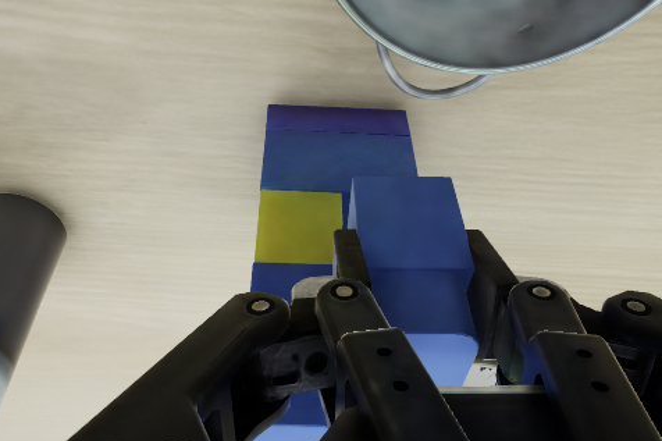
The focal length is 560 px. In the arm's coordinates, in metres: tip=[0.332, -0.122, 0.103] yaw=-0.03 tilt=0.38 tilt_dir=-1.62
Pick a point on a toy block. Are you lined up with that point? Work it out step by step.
Toy block: at (352, 124)
Going straight down, the gripper lands at: (375, 73)
Gap right in the picture ≈ -0.009 m
Gap up in the picture ≈ -0.017 m
Picture right, in the arm's axes = (cos(yaw), sin(yaw)) = (cos(-0.03), sin(-0.03)) = (1.000, -0.030)
Picture up, in the arm's axes = (-sin(yaw), cos(yaw)) = (0.030, 1.000)
Move = gap right * picture right + gap up * picture up = -0.009 * (1.000, -0.030) + (-0.017) * (0.030, 1.000) = (-0.010, -0.017) m
Target = tip + move = (0.332, -0.122) + (-0.010, -0.017) = (0.322, -0.139) m
Length of the move = sqrt((-0.010)^2 + (-0.017)^2) = 0.01972 m
Lined up (within 0.02 m)? 0.01972 < 0.02, so yes
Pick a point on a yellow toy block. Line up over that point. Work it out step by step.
Yellow toy block: at (281, 212)
Going straight down, the gripper lands at: (375, 73)
Gap right in the picture ≈ -0.039 m
Gap up in the picture ≈ -0.016 m
Picture right, in the arm's axes = (cos(yaw), sin(yaw)) = (cos(-0.03), sin(-0.03)) = (1.000, -0.030)
Picture up, in the arm's axes = (-sin(yaw), cos(yaw)) = (0.030, 1.000)
Move = gap right * picture right + gap up * picture up = -0.039 * (1.000, -0.030) + (-0.016) * (0.030, 1.000) = (-0.039, -0.015) m
Target = tip + move = (0.332, -0.122) + (-0.039, -0.015) = (0.293, -0.137) m
Length of the move = sqrt((-0.039)^2 + (-0.015)^2) = 0.042 m
Lined up already (within 0.02 m)? 0.042 >= 0.02, so no
